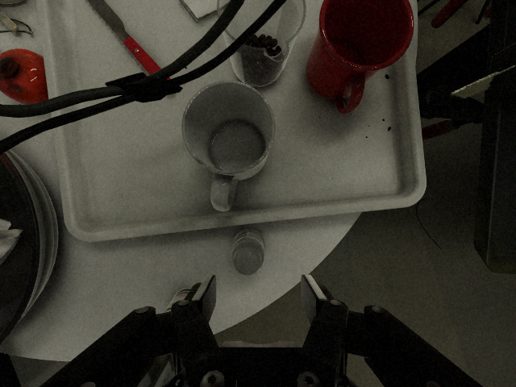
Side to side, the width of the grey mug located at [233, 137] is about 8 cm.
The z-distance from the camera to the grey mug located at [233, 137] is 27 cm.
